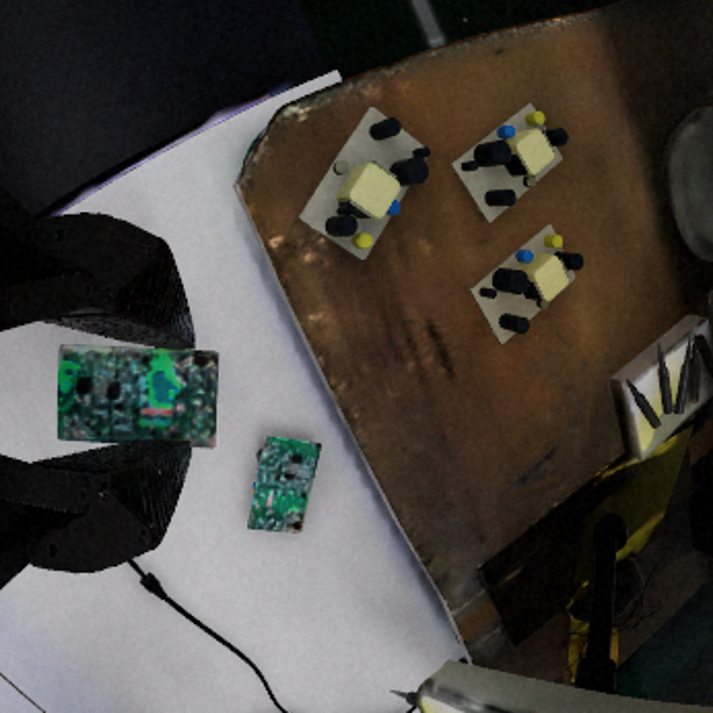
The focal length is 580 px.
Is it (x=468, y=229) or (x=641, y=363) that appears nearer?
(x=468, y=229)

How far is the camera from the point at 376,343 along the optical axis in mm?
252

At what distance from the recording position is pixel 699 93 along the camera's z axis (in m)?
0.303

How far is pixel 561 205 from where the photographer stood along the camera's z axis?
276mm

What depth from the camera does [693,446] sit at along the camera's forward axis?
14.24 inches

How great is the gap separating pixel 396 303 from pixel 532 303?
0.246 feet

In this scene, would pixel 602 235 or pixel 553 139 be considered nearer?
pixel 553 139

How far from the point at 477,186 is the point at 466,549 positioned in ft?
0.616

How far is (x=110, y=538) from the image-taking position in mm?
129

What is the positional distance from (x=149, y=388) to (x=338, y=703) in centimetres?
33.4

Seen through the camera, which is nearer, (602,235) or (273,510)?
(602,235)

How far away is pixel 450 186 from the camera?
0.250 metres

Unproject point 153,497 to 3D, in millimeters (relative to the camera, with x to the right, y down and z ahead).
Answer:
(-58, 40, 155)

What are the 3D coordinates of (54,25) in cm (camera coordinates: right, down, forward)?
(-15.9, -17.6, 24.1)

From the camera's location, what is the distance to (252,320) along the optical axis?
0.314 metres

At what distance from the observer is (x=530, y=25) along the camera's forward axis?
0.249m

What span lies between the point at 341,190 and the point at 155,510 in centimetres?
14.2
